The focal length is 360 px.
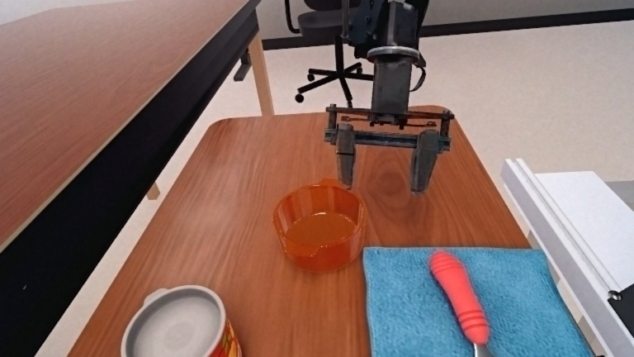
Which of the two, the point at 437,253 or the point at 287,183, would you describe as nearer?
the point at 437,253

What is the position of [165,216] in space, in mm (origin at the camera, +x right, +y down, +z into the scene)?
(-172, 44, 403)

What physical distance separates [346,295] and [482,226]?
0.507 ft

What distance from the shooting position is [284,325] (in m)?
0.28

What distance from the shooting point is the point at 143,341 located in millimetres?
230

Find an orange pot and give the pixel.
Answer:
(335, 224)

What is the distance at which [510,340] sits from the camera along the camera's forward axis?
0.798ft

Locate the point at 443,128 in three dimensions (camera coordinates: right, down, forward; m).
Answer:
(0.099, -0.039, 0.278)

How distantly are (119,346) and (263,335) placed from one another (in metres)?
0.12

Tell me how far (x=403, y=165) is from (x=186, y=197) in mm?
267

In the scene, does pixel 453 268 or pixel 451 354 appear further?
pixel 453 268

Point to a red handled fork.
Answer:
[456,285]

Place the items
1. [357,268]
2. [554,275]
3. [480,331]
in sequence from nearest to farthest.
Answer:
[480,331]
[357,268]
[554,275]

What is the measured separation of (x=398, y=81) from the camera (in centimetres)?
27.2

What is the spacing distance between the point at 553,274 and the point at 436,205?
26.0cm

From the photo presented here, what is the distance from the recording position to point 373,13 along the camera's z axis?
270 mm

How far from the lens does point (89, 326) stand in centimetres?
29.7

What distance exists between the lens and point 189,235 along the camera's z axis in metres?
0.38

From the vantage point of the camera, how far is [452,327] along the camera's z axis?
0.26m
